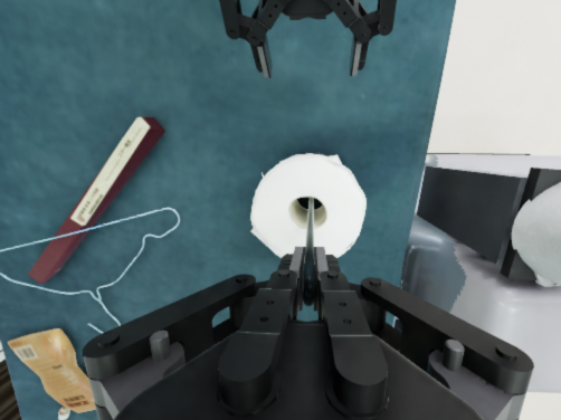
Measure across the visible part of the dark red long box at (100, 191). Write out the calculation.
Physical span ≈ 21.9 cm
Edge pixels: (69, 233), (155, 119)
Span in the image = √((155 − 69)² + (233 − 119)²) = 143 px
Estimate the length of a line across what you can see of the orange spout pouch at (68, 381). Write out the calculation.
Physical span ≈ 18.5 cm
Edge pixels: (33, 334), (89, 410)
Span in the image = √((89 − 33)² + (410 − 334)²) = 94 px
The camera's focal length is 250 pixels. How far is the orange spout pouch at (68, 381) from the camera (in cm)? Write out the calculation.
Distance = focal length × physical span / span in the image = 250 × 18.5 / 94 = 49.2 cm
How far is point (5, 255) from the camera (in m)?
0.43
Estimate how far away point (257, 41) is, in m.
0.24
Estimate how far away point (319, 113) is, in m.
0.36
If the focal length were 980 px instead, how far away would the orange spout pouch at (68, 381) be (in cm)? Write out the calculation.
Distance = focal length × physical span / span in the image = 980 × 18.5 / 94 = 192.9 cm
